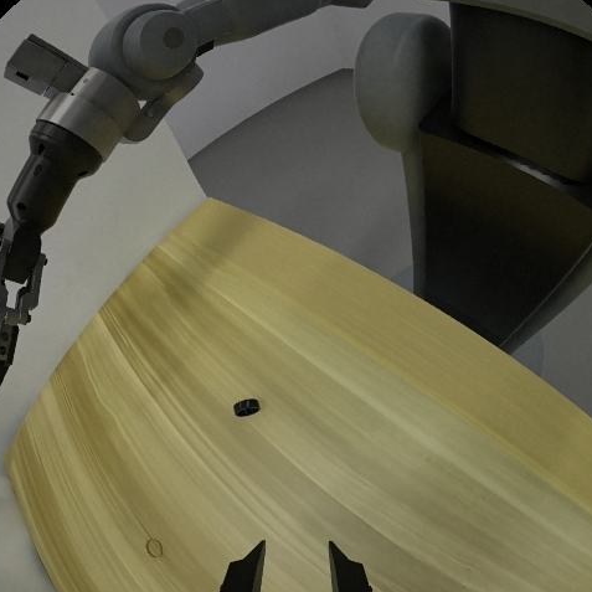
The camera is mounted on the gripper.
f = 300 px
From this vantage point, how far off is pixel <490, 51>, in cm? 10.6 cm
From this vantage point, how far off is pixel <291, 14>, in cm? 22.4 cm
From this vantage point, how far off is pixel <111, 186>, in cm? 33.6 cm
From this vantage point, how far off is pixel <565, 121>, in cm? 10.2 cm
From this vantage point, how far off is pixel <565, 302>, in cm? 21.3 cm
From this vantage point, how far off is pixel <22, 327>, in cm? 30.3 cm
